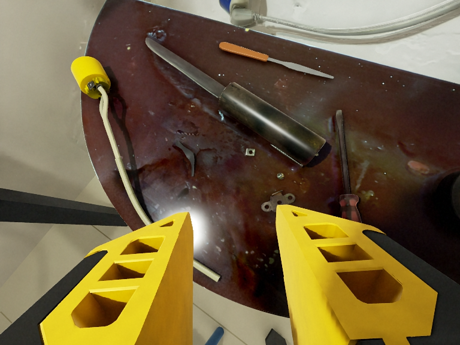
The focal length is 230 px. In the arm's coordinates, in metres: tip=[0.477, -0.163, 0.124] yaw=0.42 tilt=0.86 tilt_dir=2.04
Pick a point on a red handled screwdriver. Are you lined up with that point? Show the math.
Red handled screwdriver: at (345, 203)
Spot straight below the gripper: (242, 223)
Offset right in the image: about 0.093 m
Offset up in the image: about 0.011 m
Image right, in the arm's axes = (cos(yaw), sin(yaw)) = (cos(0.42), sin(0.42)) = (0.913, 0.408)
Image up, in the arm's axes = (-sin(yaw), cos(yaw)) = (-0.408, 0.913)
Move = offset right * image right + offset up * image up = 0.093 * (0.913, 0.408) + 0.011 * (-0.408, 0.913) = (0.080, 0.048) m
Goal = tip + move = (0.477, -0.163) + (0.080, 0.048) = (0.557, -0.115) m
Distance to move = sqrt(0.080^2 + 0.048^2) = 0.093 m
Lined up (within 0.02 m)? 0.093 >= 0.02, so no
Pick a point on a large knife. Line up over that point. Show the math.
Large knife: at (311, 142)
Spot straight below the gripper: (242, 223)
Offset right in the image: about 0.066 m
Offset up in the image: about 0.065 m
Image right, in the arm's axes = (cos(yaw), sin(yaw)) = (cos(0.42), sin(0.42)) = (0.913, 0.408)
Image up, in the arm's axes = (-sin(yaw), cos(yaw)) = (-0.408, 0.913)
Move = offset right * image right + offset up * image up = 0.066 * (0.913, 0.408) + 0.065 * (-0.408, 0.913) = (0.034, 0.086) m
Goal = tip + move = (0.477, -0.163) + (0.034, 0.086) = (0.511, -0.077) m
Distance to move = sqrt(0.034^2 + 0.086^2) = 0.092 m
Lined up before the move (within 0.02 m)? 0.092 >= 0.02, so no
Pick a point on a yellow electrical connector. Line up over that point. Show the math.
Yellow electrical connector: at (81, 66)
Spot straight below the gripper: (242, 223)
Offset right in the image: about -0.157 m
Offset up in the image: about 0.173 m
Image right, in the arm's axes = (cos(yaw), sin(yaw)) = (cos(0.42), sin(0.42)) = (0.913, 0.408)
Image up, in the arm's axes = (-sin(yaw), cos(yaw)) = (-0.408, 0.913)
Move = offset right * image right + offset up * image up = -0.157 * (0.913, 0.408) + 0.173 * (-0.408, 0.913) = (-0.214, 0.094) m
Goal = tip + move = (0.477, -0.163) + (-0.214, 0.094) = (0.263, -0.069) m
Distance to move = sqrt((-0.214)^2 + 0.094^2) = 0.234 m
Lined up before the move (within 0.02 m)? 0.234 >= 0.02, so no
